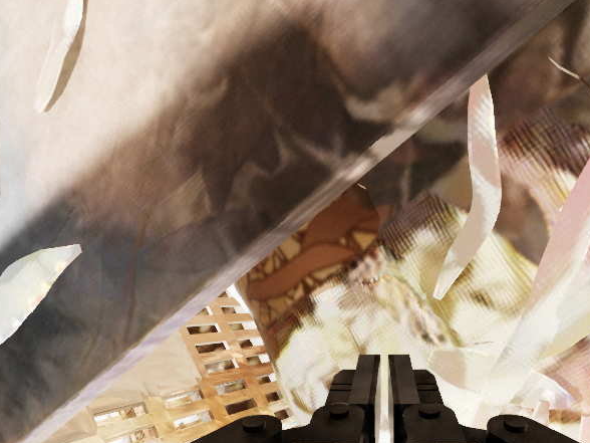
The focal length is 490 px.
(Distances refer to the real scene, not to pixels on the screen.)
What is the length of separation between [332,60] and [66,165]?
116mm

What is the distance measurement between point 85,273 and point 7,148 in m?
0.073

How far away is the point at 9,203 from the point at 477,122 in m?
0.186

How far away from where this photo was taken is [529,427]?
0.095 m

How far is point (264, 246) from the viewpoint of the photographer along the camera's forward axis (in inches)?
5.86

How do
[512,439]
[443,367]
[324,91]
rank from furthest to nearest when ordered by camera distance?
1. [443,367]
2. [324,91]
3. [512,439]

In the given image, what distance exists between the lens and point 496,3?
0.359ft

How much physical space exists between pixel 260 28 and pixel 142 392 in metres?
0.207

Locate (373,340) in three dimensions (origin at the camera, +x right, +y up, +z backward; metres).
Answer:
(0.032, -0.047, -0.188)

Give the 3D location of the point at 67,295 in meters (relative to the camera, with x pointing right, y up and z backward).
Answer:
(-0.081, -0.028, -0.194)

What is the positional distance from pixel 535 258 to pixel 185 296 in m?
0.114

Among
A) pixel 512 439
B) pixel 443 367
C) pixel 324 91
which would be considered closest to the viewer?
pixel 512 439

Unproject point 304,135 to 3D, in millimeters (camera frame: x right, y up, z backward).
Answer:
(4, 23, -138)

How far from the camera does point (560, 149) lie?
0.147m

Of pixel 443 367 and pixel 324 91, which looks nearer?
pixel 324 91

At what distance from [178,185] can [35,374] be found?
0.100 metres

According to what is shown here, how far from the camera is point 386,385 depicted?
0.605 ft

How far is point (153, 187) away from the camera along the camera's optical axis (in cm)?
17.2

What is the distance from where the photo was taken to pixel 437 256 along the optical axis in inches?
6.50

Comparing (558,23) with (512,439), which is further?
(558,23)

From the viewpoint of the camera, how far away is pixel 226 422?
29.8 centimetres

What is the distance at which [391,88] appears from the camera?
0.404 feet
